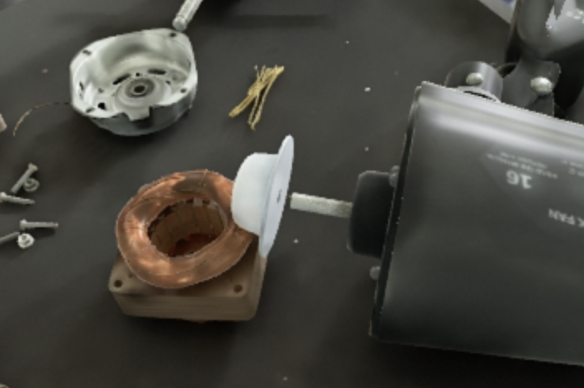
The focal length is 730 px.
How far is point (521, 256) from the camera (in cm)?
31.3
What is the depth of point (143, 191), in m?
0.398
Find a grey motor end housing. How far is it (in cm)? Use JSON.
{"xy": [138, 105], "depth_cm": 50.4}
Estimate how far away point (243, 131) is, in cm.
49.7
